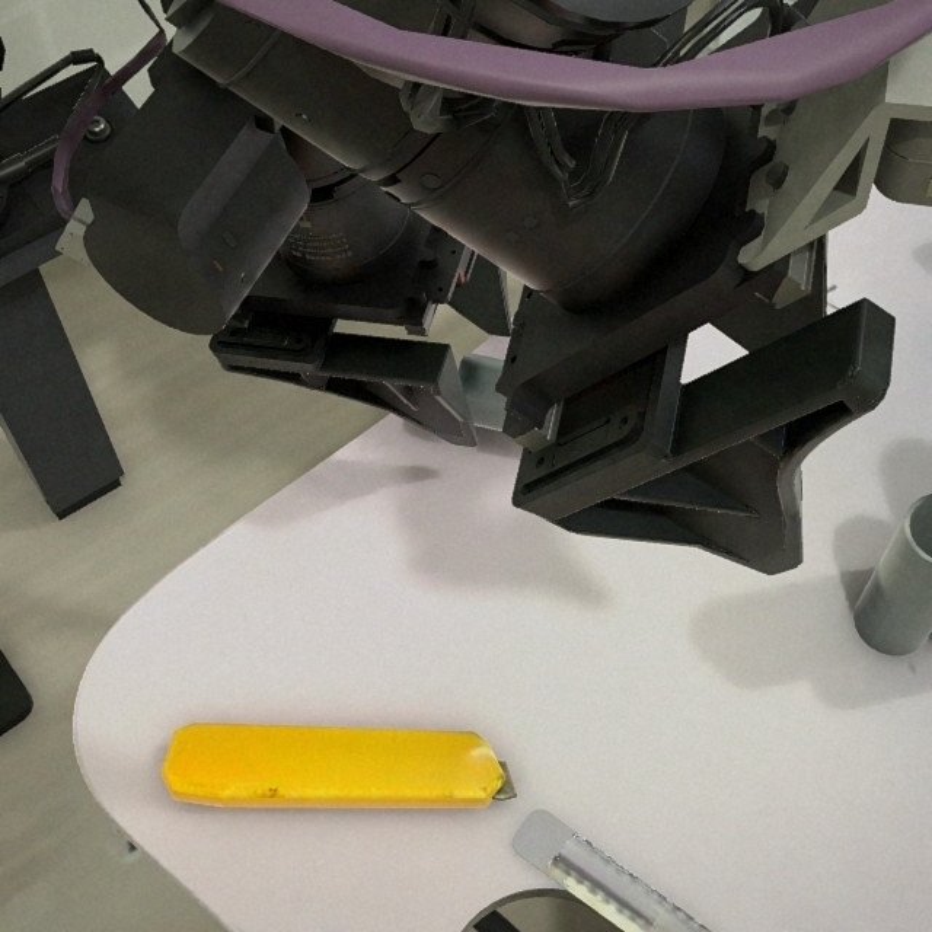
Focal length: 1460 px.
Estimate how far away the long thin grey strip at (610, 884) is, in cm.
59.0
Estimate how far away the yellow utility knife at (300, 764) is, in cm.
59.8
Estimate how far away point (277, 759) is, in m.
0.596
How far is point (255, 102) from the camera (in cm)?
29.3
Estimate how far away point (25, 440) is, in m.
0.871
